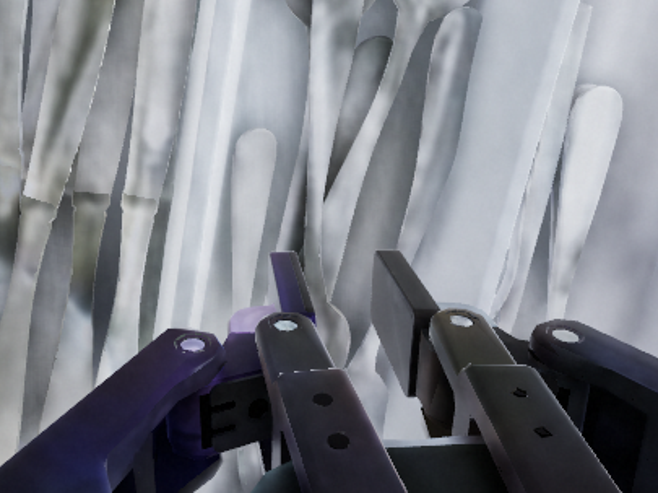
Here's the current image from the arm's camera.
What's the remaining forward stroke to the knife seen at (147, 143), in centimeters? 4.8cm.
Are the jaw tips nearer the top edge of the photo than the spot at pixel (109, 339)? Yes.
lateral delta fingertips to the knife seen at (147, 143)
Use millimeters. 54mm left.
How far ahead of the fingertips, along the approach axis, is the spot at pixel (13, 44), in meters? 0.047m.
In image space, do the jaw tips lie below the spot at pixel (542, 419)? No.
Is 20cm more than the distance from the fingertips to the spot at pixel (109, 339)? Yes.
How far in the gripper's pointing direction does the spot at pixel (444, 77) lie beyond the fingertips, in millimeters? 47mm.
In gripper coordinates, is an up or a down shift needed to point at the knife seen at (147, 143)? Up.
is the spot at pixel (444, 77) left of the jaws No.
